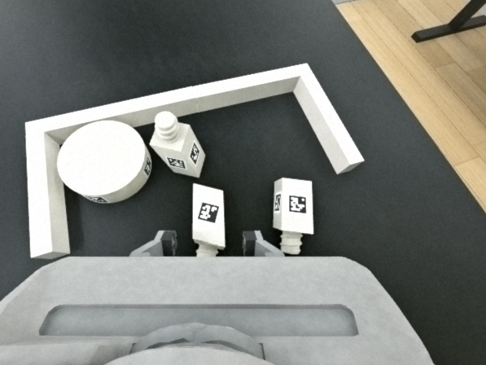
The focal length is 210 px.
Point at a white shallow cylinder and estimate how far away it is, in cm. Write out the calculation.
Pixel: (111, 163)
Edge pixels: (65, 184), (143, 142)
Apparent span = √((143 − 65)² + (184 − 142)²) = 89 px
Real span ≈ 9.7 cm
Depth = focal length × real span / apparent span = 210 × 9.7 / 89 = 22.9 cm
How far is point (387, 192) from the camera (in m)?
0.281
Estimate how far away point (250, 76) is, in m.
0.300
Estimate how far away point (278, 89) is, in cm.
31.7
